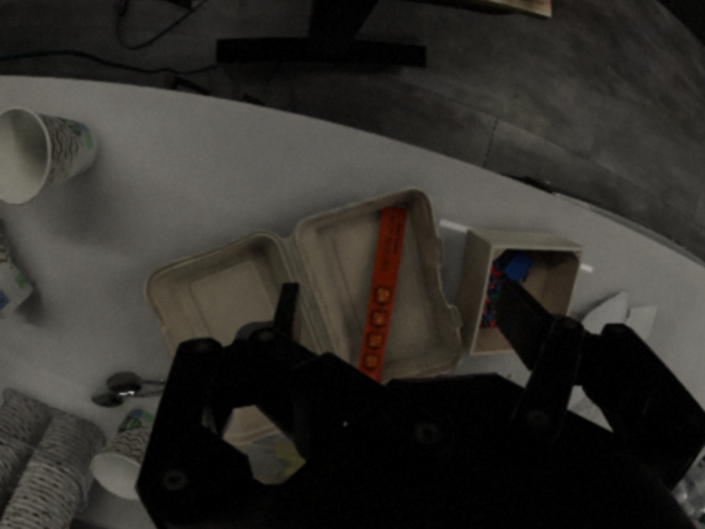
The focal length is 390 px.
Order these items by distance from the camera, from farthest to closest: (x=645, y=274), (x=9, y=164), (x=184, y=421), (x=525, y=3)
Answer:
(x=645, y=274), (x=525, y=3), (x=9, y=164), (x=184, y=421)

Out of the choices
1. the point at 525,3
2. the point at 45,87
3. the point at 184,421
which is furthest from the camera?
the point at 525,3

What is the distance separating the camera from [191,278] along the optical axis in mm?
402

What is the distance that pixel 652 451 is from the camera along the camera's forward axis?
7.3 centimetres

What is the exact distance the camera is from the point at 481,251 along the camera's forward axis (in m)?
0.41

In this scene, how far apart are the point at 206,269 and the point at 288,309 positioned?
305mm

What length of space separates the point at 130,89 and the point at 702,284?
3.186 feet

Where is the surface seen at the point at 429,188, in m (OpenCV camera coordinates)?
(0.085, -0.083, 0.421)

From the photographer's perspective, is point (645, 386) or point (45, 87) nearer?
point (645, 386)

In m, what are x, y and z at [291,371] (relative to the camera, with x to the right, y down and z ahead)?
(-0.015, 0.027, 0.094)

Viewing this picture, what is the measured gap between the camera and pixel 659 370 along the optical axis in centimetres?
9.1

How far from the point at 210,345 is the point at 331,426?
0.135ft

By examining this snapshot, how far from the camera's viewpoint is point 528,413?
0.08m

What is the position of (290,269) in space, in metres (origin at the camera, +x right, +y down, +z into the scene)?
(-0.063, 0.005, 0.392)

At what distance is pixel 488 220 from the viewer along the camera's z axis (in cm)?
44.4

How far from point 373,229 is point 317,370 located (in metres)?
0.34

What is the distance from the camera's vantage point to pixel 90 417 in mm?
462

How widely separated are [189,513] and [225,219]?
1.216 feet

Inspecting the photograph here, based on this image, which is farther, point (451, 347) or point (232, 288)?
point (451, 347)

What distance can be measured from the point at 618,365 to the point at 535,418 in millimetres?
65

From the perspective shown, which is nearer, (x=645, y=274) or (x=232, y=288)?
(x=232, y=288)

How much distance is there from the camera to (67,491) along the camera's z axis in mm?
352

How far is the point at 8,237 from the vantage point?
0.36 meters
